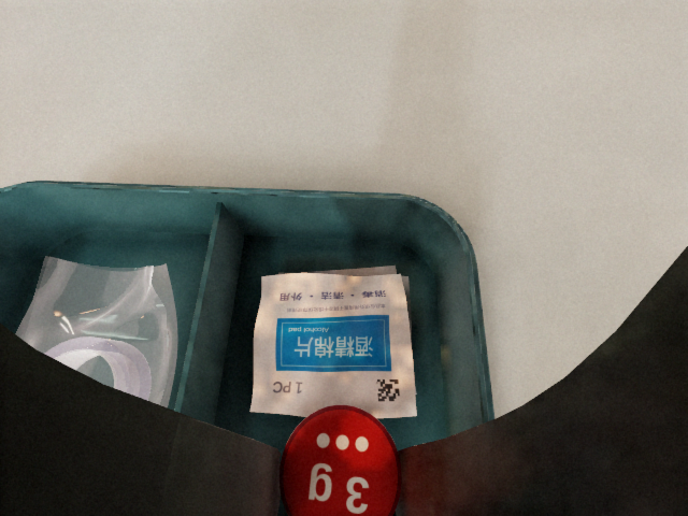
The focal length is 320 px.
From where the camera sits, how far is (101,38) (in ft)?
0.550

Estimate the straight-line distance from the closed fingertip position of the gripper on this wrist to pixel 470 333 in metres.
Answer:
0.041

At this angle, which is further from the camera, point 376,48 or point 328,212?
point 376,48

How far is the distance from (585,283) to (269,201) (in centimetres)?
12.0

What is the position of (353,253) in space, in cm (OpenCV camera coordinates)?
(0.3, -0.2, 12.3)

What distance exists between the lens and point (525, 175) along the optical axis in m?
0.139

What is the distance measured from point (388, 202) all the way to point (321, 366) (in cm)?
5.5

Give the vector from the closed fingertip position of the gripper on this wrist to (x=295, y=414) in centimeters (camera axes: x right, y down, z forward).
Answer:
(-1.4, 0.5, 2.1)

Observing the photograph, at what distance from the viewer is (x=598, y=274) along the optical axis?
0.123 m

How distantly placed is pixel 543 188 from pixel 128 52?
0.210 meters

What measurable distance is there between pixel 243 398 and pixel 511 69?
0.191 meters

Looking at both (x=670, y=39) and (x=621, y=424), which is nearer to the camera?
(x=621, y=424)

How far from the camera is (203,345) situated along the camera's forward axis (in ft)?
0.302

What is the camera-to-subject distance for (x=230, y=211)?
10.7 centimetres

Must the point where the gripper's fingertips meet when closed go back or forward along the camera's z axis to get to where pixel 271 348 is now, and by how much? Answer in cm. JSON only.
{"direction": "forward", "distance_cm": 3.0}

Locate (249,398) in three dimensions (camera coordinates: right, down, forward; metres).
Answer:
(-0.031, 0.046, 0.105)

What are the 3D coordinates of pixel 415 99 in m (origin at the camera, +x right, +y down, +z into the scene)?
(0.034, -0.076, 0.154)

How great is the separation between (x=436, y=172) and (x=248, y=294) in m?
0.093

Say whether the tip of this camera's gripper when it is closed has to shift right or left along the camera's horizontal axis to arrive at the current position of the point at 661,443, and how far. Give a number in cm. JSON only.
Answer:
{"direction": "right", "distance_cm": 1.7}

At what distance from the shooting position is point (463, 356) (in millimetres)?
89

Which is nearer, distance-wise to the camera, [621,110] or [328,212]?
[328,212]

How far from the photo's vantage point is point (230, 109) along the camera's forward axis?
15.1cm

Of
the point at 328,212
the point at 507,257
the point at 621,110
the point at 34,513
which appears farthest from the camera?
the point at 621,110

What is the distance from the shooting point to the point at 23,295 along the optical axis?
0.114 metres

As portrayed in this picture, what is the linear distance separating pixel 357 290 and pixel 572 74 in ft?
0.513

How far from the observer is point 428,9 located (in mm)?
177

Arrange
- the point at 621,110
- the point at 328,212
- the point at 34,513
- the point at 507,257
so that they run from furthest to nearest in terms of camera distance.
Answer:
the point at 621,110
the point at 507,257
the point at 328,212
the point at 34,513
